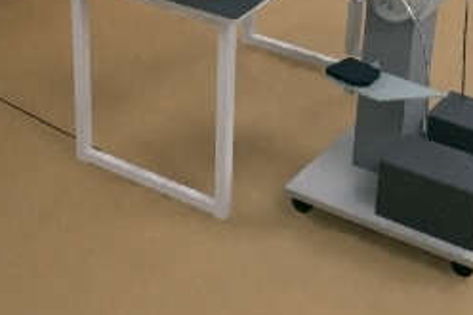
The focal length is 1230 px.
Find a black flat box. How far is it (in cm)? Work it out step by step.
Pixel: (348, 69)
Endpoints: (333, 63), (375, 81)
Apparent size = sqrt((375 - 333)^2 + (81 - 63)^2) = 46 px
True size: about 13.8 cm
Distance = focal length * true size / apparent size = 1230 * 13.8 / 46 = 369.0 cm
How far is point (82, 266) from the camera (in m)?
3.679
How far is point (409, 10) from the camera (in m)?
3.482
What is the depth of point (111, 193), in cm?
401.6
